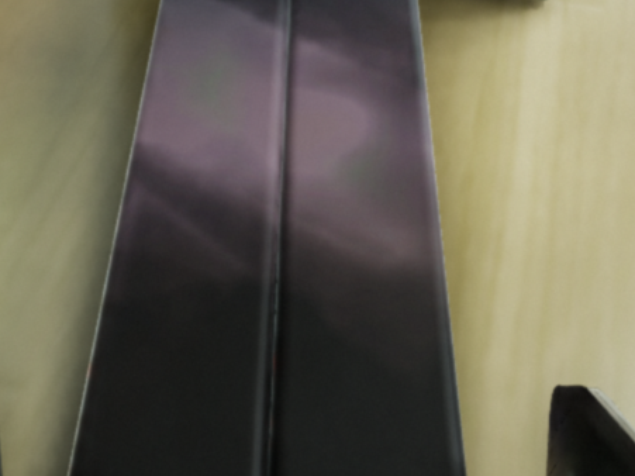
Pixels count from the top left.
> Which has the lower depth value, the spot at <207, 185> or the dark block at pixel <297, 348>?
dark block at pixel <297, 348>
> distance from camera to the spot at <95, 199> (meters)?
0.191
> Identify whichever of the spot at <372, 75> and the spot at <245, 473> lies farther from the camera.
spot at <372, 75>
> I want to know how far the dark block at pixel <297, 348> is from the spot at <95, 199>. In meters, please.
0.070
> Need depth of the spot at <621, 340> from the camera. In meters, please.
0.167
